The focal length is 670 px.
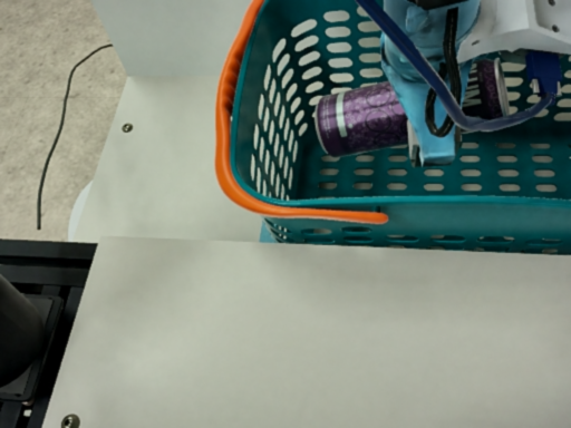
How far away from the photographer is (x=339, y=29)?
727 mm

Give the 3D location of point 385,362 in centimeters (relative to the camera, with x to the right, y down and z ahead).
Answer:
(6.7, 10.0, 45.0)

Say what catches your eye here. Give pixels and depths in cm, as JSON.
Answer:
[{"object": "teal basket", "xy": [489, 205], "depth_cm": 43.8}]

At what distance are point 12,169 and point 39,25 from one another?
517 mm

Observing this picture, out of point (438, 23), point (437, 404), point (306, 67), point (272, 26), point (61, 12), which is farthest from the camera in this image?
point (61, 12)

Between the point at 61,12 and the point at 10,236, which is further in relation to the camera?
the point at 61,12

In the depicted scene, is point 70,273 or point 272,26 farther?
point 272,26

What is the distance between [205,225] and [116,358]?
245 millimetres

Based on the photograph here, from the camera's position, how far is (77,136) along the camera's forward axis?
1680mm

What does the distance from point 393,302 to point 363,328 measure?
2.9 centimetres

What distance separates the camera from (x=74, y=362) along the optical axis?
0.483 meters

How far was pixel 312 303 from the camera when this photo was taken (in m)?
0.480

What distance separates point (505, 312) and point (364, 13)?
379 millimetres

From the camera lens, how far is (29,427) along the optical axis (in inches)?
18.42

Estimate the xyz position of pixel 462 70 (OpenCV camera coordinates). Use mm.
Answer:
(121, -98, 458)

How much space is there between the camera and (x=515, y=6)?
1.344 feet

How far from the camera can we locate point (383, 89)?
0.559m

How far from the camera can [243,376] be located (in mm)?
459
